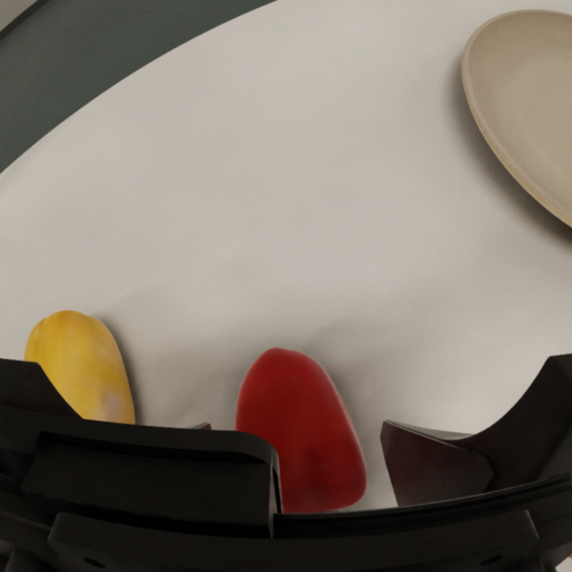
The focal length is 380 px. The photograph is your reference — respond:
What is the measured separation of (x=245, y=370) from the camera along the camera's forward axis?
8.33 inches

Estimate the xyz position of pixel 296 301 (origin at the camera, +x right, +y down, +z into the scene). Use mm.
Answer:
(6, 9, 215)

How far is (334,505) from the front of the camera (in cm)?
14.0

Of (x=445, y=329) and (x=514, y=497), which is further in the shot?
(x=445, y=329)

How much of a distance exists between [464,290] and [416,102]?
13.8 centimetres

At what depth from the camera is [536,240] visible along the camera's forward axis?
0.624ft

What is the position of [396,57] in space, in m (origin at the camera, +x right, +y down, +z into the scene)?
(0.083, -0.178, 0.248)

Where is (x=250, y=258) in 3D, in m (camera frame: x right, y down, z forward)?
(-0.022, -0.017, 0.229)

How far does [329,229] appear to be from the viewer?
0.22m

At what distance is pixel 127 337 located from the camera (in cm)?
23.5

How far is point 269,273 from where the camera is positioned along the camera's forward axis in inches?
8.80

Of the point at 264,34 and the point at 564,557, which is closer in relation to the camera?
the point at 564,557

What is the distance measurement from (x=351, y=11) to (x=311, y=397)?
0.32 m

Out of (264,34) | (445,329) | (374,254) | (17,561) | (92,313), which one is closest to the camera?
(17,561)

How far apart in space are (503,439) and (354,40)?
307mm

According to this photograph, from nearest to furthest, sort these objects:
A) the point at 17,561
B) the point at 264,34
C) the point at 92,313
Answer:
the point at 17,561, the point at 92,313, the point at 264,34

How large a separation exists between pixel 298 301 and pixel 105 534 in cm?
18.9

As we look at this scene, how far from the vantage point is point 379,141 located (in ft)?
0.76

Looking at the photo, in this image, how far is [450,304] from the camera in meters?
0.19

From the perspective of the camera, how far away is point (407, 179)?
21.9 centimetres

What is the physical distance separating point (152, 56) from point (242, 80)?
175.8 centimetres

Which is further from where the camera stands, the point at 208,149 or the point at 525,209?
the point at 208,149

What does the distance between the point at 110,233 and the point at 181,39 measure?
1.81 metres
